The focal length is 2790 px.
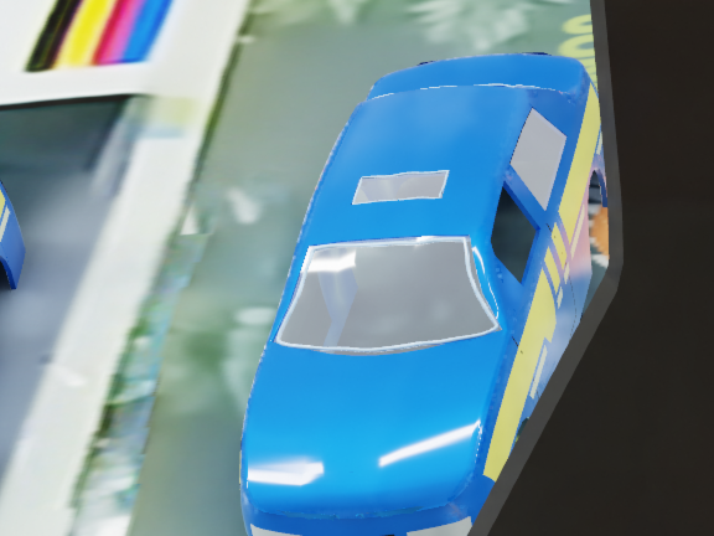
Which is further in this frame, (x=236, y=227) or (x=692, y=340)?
(x=236, y=227)

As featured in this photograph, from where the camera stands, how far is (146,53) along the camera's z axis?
0.635m

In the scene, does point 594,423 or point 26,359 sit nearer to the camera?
point 594,423

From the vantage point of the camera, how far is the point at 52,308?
55.5cm

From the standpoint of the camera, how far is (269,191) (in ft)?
1.888

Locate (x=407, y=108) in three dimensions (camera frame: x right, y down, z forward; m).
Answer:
(0.009, -0.029, 0.512)

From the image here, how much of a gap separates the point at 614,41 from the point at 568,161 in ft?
0.947

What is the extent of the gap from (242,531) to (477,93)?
93 millimetres

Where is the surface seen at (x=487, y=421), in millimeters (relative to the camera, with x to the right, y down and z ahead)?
(21, 25, 455)

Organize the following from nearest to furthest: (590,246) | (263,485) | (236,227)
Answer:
1. (263,485)
2. (590,246)
3. (236,227)

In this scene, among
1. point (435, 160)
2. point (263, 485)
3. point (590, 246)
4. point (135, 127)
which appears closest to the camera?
point (263, 485)

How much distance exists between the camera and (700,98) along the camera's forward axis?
222 mm

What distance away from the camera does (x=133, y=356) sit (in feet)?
1.758

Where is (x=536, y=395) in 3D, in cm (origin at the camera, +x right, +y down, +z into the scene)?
(3.0, 2.2, 47.5)

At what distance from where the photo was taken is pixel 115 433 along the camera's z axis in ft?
1.694

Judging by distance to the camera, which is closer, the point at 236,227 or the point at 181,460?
the point at 181,460

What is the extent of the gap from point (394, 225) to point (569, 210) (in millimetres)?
40

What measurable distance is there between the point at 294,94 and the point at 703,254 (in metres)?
0.385

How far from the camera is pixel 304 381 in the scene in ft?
1.545

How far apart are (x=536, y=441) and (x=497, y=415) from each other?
8.79 inches

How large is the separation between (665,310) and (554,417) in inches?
0.54

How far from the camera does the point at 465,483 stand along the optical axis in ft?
1.476

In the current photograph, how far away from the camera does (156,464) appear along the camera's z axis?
0.505 meters
